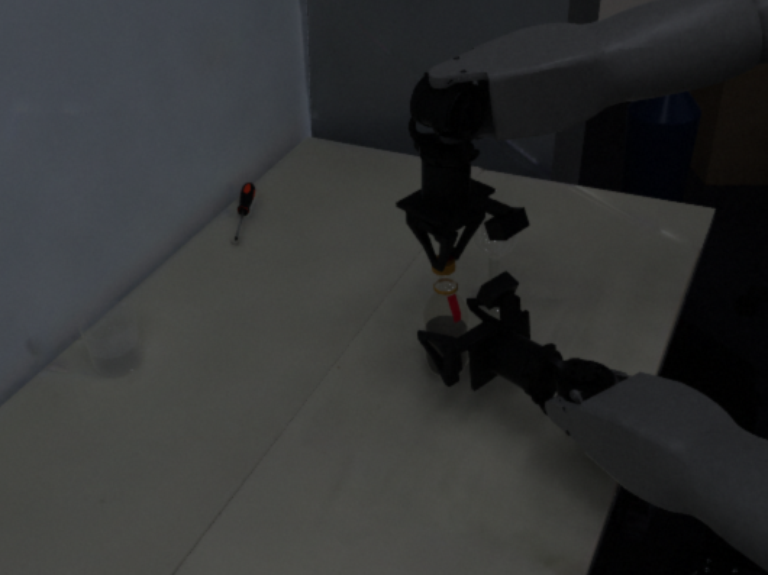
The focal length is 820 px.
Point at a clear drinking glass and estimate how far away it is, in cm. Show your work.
Pixel: (99, 330)
Edge pixels: (103, 304), (118, 376)
Size in the image = √((118 - 103)² + (376 - 304)²) = 74 px
Real size ≈ 11.0 cm
Distance = focal length · real size / size in the image = 820 · 11.0 / 74 = 121.9 cm
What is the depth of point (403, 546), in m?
0.902
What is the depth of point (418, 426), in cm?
104.6
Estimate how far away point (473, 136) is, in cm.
92.2
